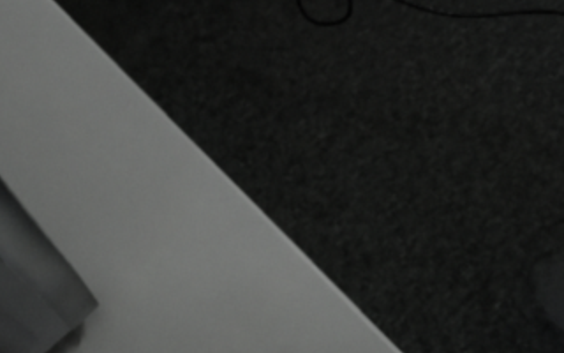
Query: How far back from the lens is pixel (x=554, y=214) (meters)? Format: JSON
Result: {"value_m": 1.50}
Query: Please give distance of pixel (x=66, y=156) from pixel (x=552, y=232). [meters] Format: JSON
Result: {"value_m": 1.12}
Query: Report the depth value at pixel (x=439, y=279). [meters] Format: JSON
Result: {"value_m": 1.45}
Query: what is distance of pixel (x=66, y=156) to the camera
[meters] Format: JSON
Result: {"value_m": 0.57}
Query: Looking at this photo, what's the depth of pixel (x=552, y=232) (meters)? Format: JSON
Result: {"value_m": 1.49}
Query: pixel (x=189, y=209) or pixel (x=485, y=124) nearer to camera
Format: JSON
Result: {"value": "pixel (x=189, y=209)"}
